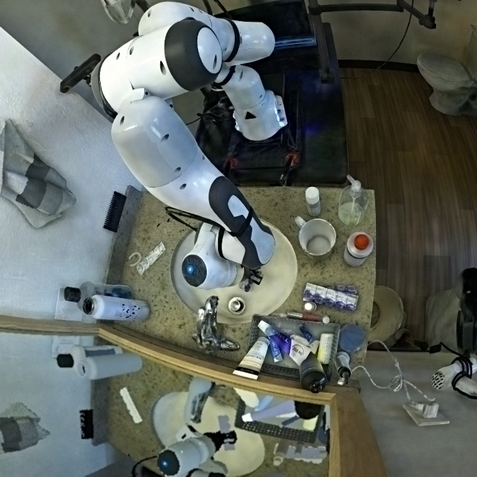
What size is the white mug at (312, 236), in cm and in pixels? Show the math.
Real span: about 9.2 cm
Edges: (298, 240), (335, 232)
Apparent span = sqrt((335 - 298)^2 + (240 - 232)^2) = 38 px
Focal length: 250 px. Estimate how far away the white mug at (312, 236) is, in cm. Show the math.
Distance from the camera = focal length * real span / apparent span = 250 * 9.2 / 38 = 60.5 cm
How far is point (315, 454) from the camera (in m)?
0.23
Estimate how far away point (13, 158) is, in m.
0.44
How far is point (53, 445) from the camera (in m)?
0.14
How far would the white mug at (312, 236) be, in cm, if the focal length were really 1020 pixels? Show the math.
Distance from the camera = focal length * real span / apparent span = 1020 * 9.2 / 38 = 246.9 cm
